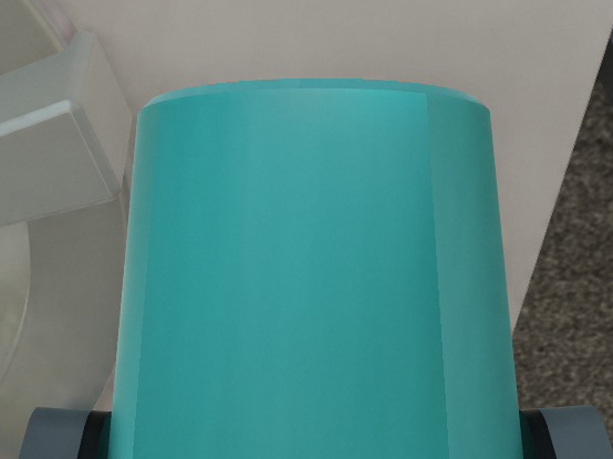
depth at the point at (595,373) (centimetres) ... 85.4
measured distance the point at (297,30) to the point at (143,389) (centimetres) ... 7.3
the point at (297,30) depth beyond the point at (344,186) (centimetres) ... 6.5
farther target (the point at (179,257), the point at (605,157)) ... point at (605,157)
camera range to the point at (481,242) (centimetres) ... 11.5
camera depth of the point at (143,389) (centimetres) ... 11.3
